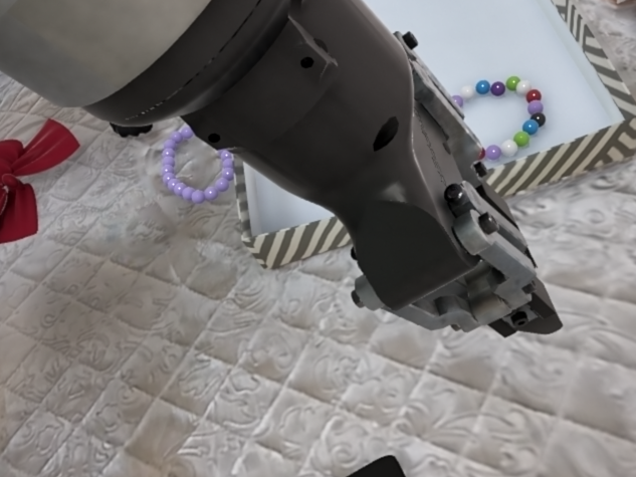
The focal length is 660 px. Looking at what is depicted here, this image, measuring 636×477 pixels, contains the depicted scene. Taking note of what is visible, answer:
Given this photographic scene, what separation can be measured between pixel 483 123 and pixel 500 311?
257 mm

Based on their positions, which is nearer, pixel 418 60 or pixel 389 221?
pixel 389 221

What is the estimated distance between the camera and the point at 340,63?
142mm

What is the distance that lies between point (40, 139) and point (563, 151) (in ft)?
1.314

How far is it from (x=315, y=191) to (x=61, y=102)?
0.210 feet

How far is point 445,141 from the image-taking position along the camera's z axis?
212 millimetres

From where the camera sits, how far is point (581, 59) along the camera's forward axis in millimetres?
423

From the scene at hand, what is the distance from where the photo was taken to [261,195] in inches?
17.71

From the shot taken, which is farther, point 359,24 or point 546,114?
point 546,114

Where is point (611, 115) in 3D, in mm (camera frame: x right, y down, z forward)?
(176, -74, 397)

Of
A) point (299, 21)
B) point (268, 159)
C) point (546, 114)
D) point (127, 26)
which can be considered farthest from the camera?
point (546, 114)

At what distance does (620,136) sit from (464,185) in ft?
0.778

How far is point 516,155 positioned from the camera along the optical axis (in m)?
0.406

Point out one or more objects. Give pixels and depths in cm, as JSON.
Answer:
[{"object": "multicolour round bead bracelet", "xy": [499, 89], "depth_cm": 43.1}, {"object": "purple beaded bracelet", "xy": [176, 185], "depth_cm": 47.1}, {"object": "red fabric hair bow", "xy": [57, 142], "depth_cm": 52.3}]

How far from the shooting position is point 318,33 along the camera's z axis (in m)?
0.136

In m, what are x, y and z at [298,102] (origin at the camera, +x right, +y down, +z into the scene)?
(-0.004, -0.029, 0.139)

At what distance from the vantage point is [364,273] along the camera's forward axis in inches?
6.53

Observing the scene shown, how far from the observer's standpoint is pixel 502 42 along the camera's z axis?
46.7 cm
